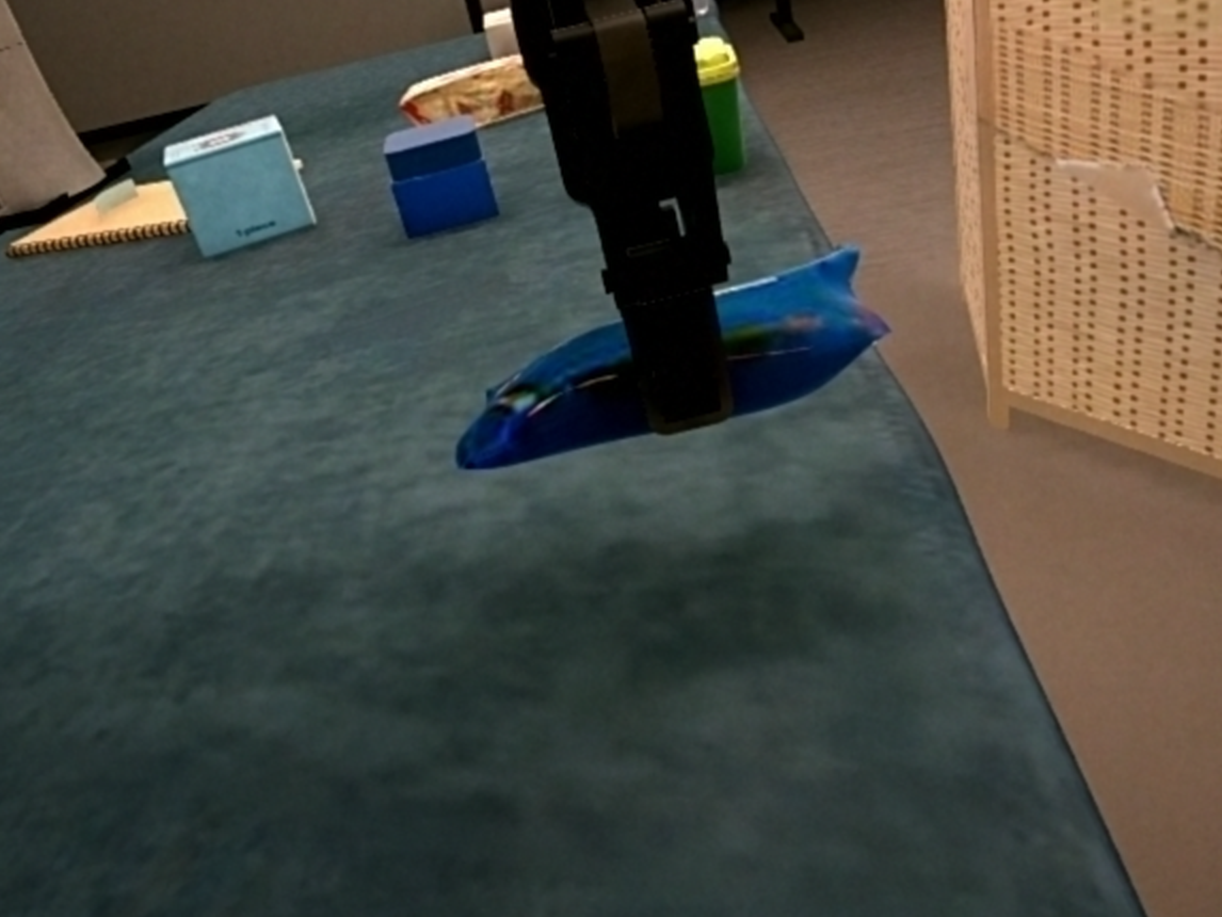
Edge to edge, the light blue box at (261, 184) spans 8cm.
The blue block at (427, 178) is roughly 6cm across.
Between the light blue box at (261, 184) and the tan notebook at (129, 220), the lens is nearest to the light blue box.
Between the blue shiny packet at (777, 320) and the blue block at (427, 178), the lens is nearest to the blue shiny packet.
